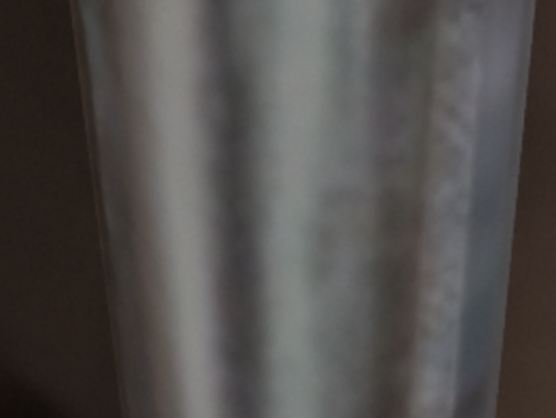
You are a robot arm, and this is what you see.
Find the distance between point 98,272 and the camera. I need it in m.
0.119 m
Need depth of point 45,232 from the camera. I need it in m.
0.118 m
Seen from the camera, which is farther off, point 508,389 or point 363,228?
point 508,389
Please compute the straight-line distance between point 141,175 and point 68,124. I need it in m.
0.053 m
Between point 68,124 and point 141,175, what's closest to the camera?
point 141,175
